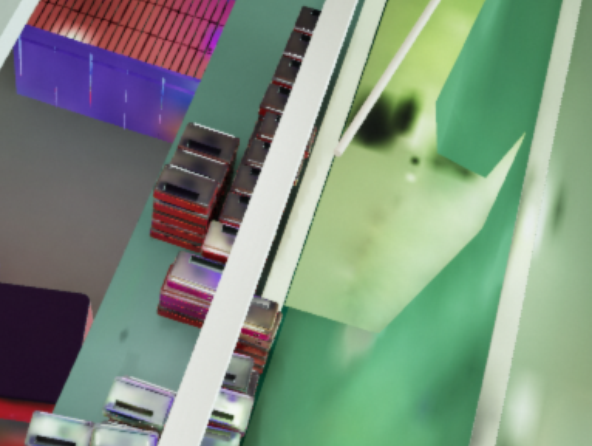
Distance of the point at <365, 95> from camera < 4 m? yep
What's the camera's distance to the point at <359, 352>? The camera is 2.43 m from the point at <359, 352>.
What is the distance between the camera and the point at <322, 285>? It's 2.49 m away.
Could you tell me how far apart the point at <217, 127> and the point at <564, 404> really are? Just about 0.93 m.
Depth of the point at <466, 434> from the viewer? That's 2.36 m.
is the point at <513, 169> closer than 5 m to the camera yep
